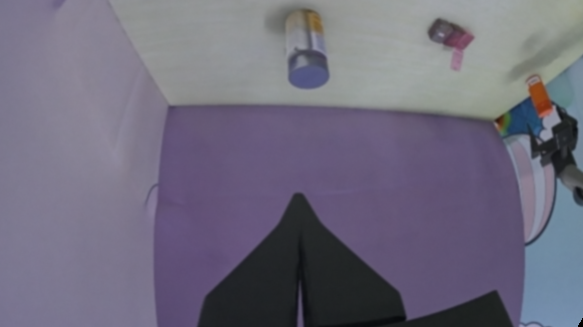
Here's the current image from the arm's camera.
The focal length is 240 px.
Give the two-axis move, ignoring depth, that centers the gripper on the pill bottle near (308, 27).
[A] right 1.9 cm, down 7.8 cm [B] right 1.9 cm, up 7.8 cm

B

In gripper-forward terms, how far away is the pill bottle near (308, 27) from the tips?
[A] 66.0 cm [B] 39.4 cm [C] 110.6 cm [D] 23.5 cm

D

Shift needed to aim at the point at (470, 38), excluding any forward motion?
[A] right 31.0 cm, up 9.9 cm [B] left 31.0 cm, down 9.9 cm [C] right 31.0 cm, down 9.9 cm [D] left 31.0 cm, up 9.9 cm

A

Which gripper-frame move puts the fingers right at the point at (306, 53)?
[A] right 1.5 cm, down 4.6 cm, forward 20.5 cm [B] right 1.5 cm, up 4.6 cm, forward 20.5 cm

B

What is the depth gap between the gripper fingertips and the point at (470, 38), along the approach direction only?
[A] 26.9 cm [B] 19.0 cm

A

how far is the point at (303, 66) off the gripper line vertically in the hand cam
[A] down 3.2 cm [B] up 3.2 cm

B

